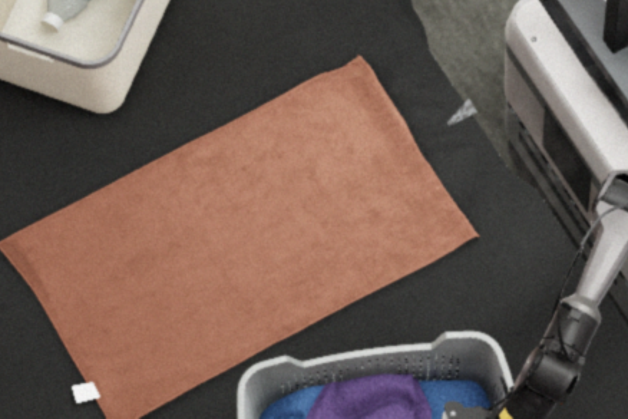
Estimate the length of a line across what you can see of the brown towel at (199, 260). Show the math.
Real size ≈ 58.6 cm
Endpoints: (58, 335), (417, 147)
Size in the image = √((417 − 58)² + (335 − 147)²) = 405 px
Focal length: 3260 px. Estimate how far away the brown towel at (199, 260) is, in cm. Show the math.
Depth = focal length × real size / size in the image = 3260 × 58.6 / 405 = 471.7 cm
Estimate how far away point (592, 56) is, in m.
4.846
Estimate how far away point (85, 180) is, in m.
4.762
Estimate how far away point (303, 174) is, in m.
4.745
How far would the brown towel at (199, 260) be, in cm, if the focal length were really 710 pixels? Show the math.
Depth = focal length × real size / size in the image = 710 × 58.6 / 405 = 102.7 cm
